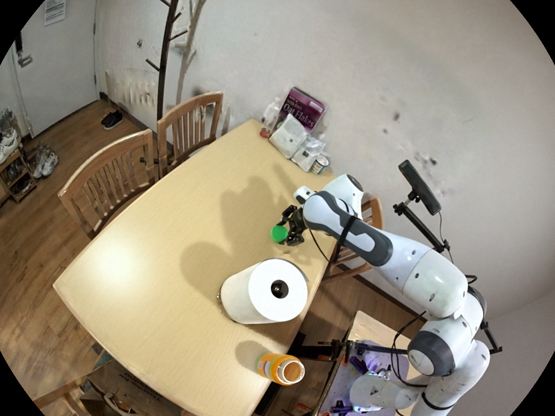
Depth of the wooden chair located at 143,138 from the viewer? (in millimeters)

734 mm

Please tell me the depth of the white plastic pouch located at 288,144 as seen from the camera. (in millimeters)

1082 mm

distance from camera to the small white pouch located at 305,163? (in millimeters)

1104 mm

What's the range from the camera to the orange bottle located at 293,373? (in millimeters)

488 mm

